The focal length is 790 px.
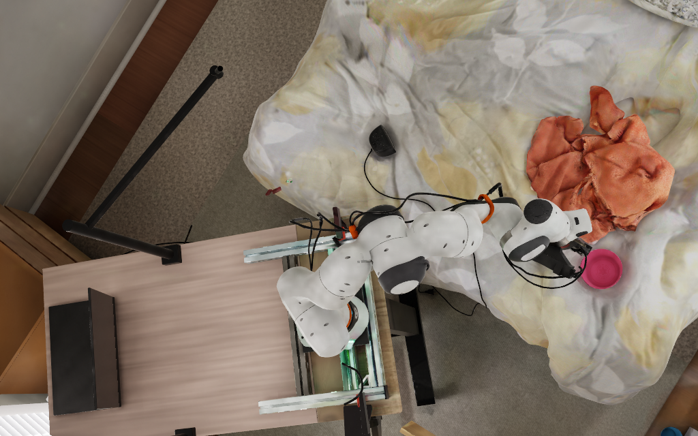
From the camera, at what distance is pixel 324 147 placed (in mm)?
2605

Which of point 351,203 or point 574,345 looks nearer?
point 574,345

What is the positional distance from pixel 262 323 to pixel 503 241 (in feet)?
2.802

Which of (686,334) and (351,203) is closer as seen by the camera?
(351,203)

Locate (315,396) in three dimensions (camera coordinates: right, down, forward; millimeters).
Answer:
(-99, 536, 2354)

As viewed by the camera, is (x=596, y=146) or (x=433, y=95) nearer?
(x=596, y=146)

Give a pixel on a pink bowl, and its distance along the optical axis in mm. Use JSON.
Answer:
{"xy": [601, 272], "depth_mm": 2330}

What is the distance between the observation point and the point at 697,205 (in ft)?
7.422

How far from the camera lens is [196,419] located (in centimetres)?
247.3

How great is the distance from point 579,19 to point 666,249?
785 mm

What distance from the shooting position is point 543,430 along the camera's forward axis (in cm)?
295.2

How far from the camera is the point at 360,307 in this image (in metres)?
2.318

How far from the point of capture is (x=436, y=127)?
8.295 feet

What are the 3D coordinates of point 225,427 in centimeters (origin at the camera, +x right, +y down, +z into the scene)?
(-38.5, 65.2, 244.6)

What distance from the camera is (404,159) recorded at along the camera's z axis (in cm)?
253.6

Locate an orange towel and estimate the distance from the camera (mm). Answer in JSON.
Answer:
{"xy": [560, 161], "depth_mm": 2372}

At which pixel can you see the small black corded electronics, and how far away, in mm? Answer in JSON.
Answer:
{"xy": [378, 141], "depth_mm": 2539}

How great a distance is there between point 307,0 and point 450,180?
4.670ft

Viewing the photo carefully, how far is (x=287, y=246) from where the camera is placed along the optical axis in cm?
245.7

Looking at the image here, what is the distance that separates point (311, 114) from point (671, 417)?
1701 mm
